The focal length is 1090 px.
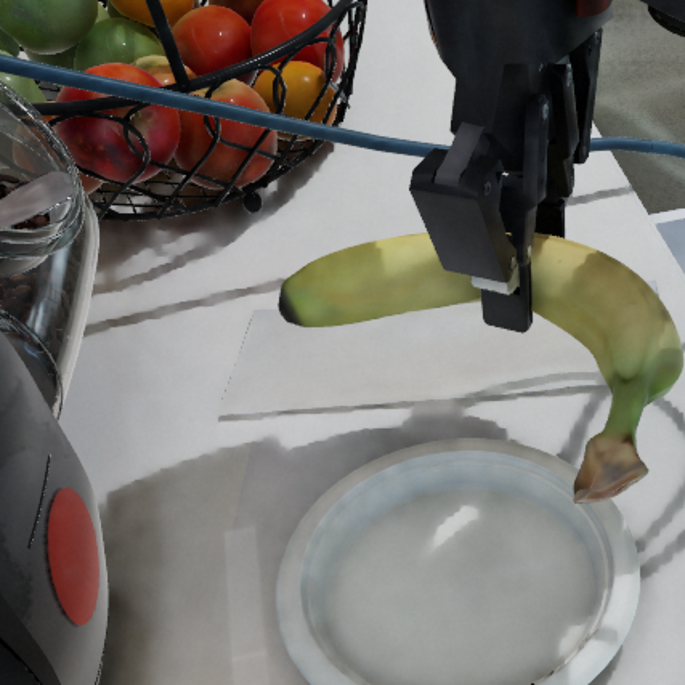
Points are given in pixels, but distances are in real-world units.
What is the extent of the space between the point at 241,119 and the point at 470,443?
0.709 ft

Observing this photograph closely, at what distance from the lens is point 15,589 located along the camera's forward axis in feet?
1.21

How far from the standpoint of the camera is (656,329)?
16.21 inches

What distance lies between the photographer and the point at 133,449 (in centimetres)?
55.7

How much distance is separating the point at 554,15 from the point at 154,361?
12.57 inches

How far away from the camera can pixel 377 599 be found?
1.508 feet

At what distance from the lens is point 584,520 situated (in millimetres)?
461

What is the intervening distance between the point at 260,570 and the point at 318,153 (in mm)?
351

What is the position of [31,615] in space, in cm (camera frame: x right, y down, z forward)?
(-10.2, 9.1, 37.5)

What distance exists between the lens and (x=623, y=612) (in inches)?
16.42

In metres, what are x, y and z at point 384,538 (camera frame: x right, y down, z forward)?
(0.019, 0.087, 0.484)

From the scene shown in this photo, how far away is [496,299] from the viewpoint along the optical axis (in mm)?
458

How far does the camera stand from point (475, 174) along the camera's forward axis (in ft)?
1.24
